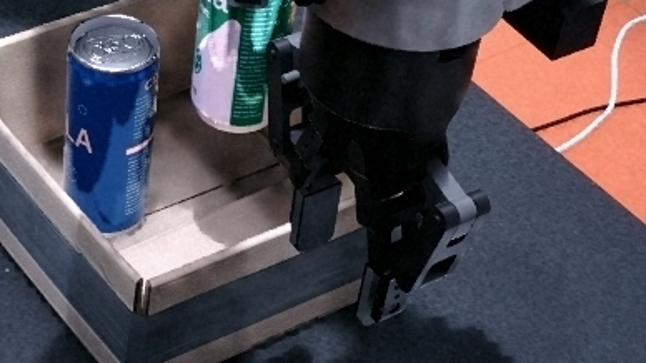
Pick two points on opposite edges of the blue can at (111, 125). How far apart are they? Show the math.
Physical span ≈ 5.2 cm
Edges: (65, 124), (154, 127)
Span in the image = √((154 - 65)² + (127 - 124)²) = 89 px
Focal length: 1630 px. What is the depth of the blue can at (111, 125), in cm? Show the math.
Depth = focal length · physical span / span in the image = 1630 · 5.2 / 89 = 95.2 cm
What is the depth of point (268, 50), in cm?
74.8
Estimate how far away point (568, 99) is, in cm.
231.1
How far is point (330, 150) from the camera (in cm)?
73.3
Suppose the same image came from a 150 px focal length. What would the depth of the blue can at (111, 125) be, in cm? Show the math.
Depth = focal length · physical span / span in the image = 150 · 5.2 / 89 = 8.8 cm
